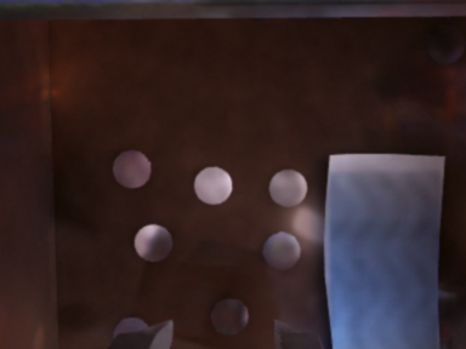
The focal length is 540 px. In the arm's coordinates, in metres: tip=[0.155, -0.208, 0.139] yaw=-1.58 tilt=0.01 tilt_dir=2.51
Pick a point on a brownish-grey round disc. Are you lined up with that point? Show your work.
Brownish-grey round disc: pixel (233, 321)
Where the gripper would land: (237, 245)
Error right in the picture: about -0.003 m
Error up in the picture: about -0.051 m
Picture right, in the arm's axes = (cos(yaw), sin(yaw)) = (cos(-1.58), sin(-1.58)) = (-0.009, -1.000)
Picture up, in the arm's axes = (-sin(yaw), cos(yaw)) = (1.000, -0.009)
Move = error right * picture right + error up * picture up = -0.003 * (-0.009, -1.000) + (-0.051) * (1.000, -0.009) = (-0.051, 0.003) m
Goal = tip + move = (0.155, -0.208) + (-0.051, 0.003) = (0.104, -0.205) m
Length of the move = sqrt((-0.051)^2 + 0.003^2) = 0.051 m
Lined up (within 0.02 m)? 0.051 >= 0.02, so no
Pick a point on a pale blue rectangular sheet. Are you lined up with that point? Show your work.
Pale blue rectangular sheet: pixel (373, 249)
Where the gripper would land: (237, 245)
Error right in the picture: about 0.087 m
Error up in the picture: about 0.000 m
Picture right, in the arm's axes = (cos(yaw), sin(yaw)) = (cos(-1.58), sin(-1.58)) = (-0.009, -1.000)
Picture up, in the arm's axes = (-sin(yaw), cos(yaw)) = (1.000, -0.009)
Move = error right * picture right + error up * picture up = 0.087 * (-0.009, -1.000) + 0.000 * (1.000, -0.009) = (-0.001, -0.087) m
Goal = tip + move = (0.155, -0.208) + (-0.001, -0.087) = (0.154, -0.295) m
Length of the move = sqrt((-0.001)^2 + (-0.087)^2) = 0.087 m
Lined up (within 0.02 m)? 0.087 >= 0.02, so no
